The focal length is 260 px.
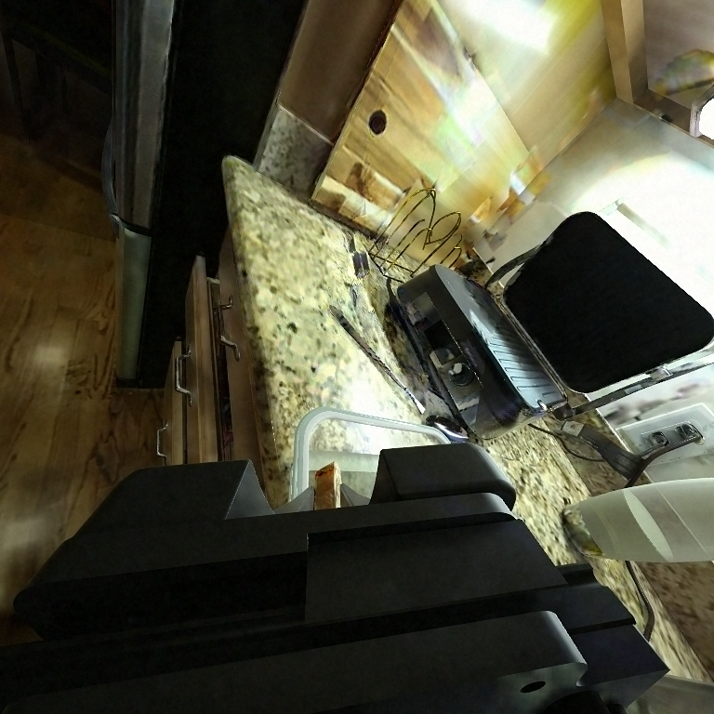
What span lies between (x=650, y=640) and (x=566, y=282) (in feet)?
1.815

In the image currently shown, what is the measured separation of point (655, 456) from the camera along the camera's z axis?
40.9 centimetres

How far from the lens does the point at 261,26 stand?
1.133ft

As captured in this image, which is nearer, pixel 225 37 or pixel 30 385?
pixel 225 37

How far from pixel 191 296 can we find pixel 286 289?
330mm

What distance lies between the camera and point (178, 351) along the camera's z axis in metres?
0.716

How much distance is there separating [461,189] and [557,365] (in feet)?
1.423

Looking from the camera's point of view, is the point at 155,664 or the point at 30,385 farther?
the point at 30,385

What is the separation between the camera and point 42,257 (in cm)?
100.9

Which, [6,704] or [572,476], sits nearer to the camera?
[6,704]

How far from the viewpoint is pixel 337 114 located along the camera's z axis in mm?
433

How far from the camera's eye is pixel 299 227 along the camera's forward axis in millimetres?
432

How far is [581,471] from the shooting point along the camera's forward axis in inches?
21.28

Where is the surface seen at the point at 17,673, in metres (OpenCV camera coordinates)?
(-0.035, 0.032, 0.027)

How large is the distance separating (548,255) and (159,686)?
0.658 meters

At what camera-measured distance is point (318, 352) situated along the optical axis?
0.978 feet

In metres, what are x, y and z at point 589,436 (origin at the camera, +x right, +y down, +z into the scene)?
(0.412, 0.141, 0.461)
